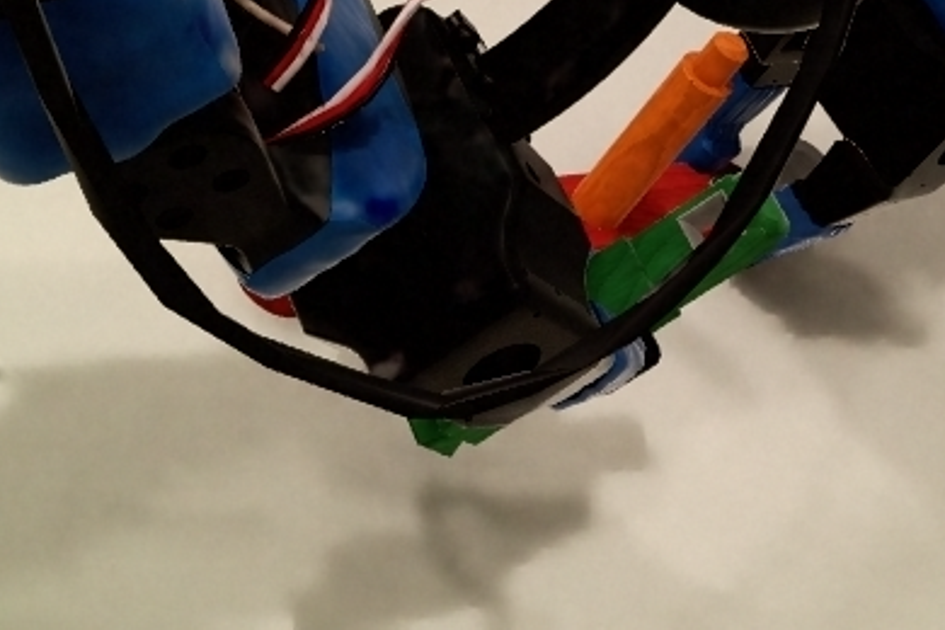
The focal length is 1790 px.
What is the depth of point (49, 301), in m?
0.394
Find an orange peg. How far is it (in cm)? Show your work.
Position in the image: (667, 107)
Opposite edges: (639, 109), (685, 147)
Span in pixels = sqrt((685 - 639)^2 + (147 - 109)^2) = 60 px
Real span ≈ 1.5 cm
Distance from the camera = focal length * real span / span in pixels = 1790 * 1.5 / 60 = 44.8 cm
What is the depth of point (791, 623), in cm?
44.2
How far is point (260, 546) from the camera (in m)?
0.381
